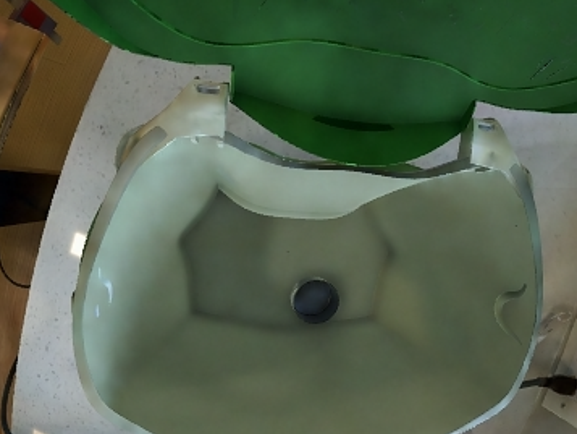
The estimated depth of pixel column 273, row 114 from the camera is 0.18 m.
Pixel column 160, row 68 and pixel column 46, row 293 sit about 0.26 m from each other.
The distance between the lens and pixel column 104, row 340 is 0.22 m.
